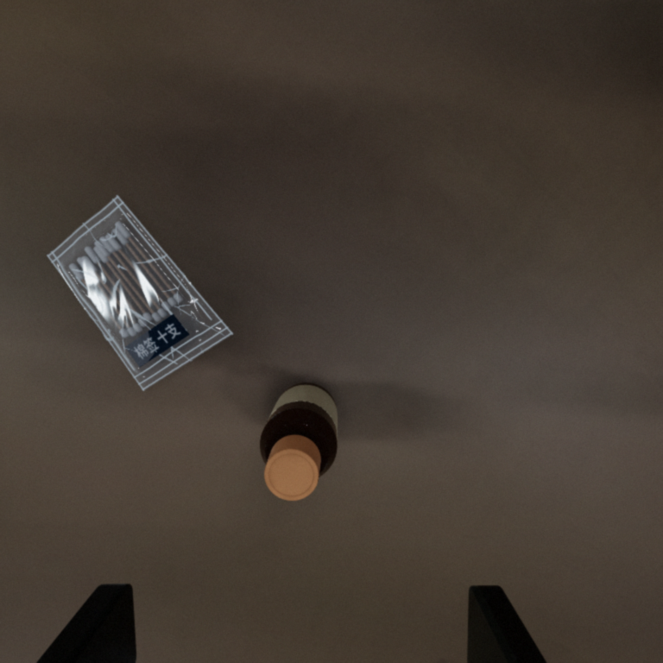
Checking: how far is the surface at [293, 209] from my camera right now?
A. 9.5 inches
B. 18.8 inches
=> A
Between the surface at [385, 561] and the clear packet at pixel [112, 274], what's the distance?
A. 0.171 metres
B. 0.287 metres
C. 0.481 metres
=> B
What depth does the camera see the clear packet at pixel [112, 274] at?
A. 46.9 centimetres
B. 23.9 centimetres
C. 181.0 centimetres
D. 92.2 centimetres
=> B
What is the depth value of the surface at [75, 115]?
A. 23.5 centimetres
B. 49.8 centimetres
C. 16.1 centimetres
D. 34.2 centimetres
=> A
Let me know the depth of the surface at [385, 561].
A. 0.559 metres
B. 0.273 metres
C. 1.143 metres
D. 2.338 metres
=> B
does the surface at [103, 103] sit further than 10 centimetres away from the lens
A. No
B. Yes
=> B
